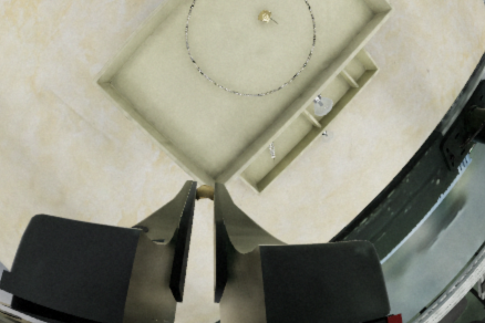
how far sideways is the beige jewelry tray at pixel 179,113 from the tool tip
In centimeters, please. Left 2.6 cm
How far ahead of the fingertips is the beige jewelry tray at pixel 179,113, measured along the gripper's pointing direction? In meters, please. 0.078 m
